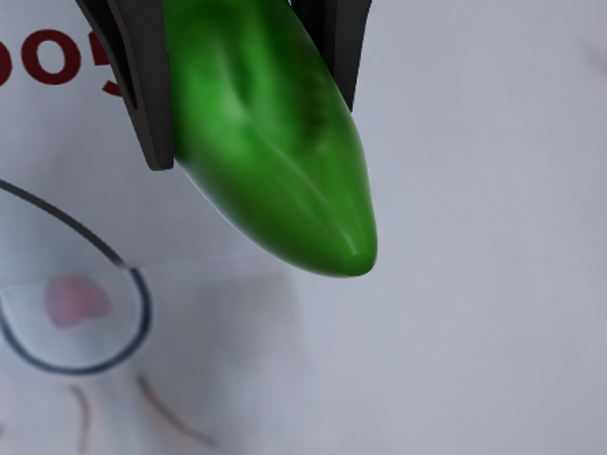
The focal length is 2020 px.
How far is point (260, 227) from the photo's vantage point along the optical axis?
17.31 inches

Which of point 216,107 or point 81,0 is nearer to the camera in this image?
point 216,107

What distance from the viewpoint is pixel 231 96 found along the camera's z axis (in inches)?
17.81

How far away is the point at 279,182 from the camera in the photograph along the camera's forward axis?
434mm

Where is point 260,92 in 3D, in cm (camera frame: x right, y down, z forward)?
(-1.0, -3.0, 45.4)

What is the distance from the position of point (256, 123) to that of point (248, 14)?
0.039 metres

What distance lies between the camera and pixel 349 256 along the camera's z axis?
1.396 feet

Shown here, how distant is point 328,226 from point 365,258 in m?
0.011

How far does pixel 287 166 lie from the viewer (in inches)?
17.16

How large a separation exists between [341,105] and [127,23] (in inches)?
2.02

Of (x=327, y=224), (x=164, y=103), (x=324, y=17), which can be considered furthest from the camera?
(x=324, y=17)

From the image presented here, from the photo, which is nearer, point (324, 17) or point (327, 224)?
point (327, 224)

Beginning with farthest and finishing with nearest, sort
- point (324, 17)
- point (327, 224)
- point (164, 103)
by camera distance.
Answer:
1. point (324, 17)
2. point (164, 103)
3. point (327, 224)

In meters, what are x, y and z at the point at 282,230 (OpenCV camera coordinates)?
(-0.005, 0.001, 0.434)

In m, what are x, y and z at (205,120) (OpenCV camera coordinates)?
(-0.022, -0.024, 0.452)

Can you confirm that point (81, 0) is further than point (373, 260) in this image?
Yes

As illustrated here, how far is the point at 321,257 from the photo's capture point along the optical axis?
0.429m

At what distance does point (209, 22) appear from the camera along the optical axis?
1.542ft

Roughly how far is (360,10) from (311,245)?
0.221 ft

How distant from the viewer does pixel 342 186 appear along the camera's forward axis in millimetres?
433

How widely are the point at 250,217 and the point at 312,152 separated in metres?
0.020

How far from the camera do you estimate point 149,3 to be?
45.1 cm
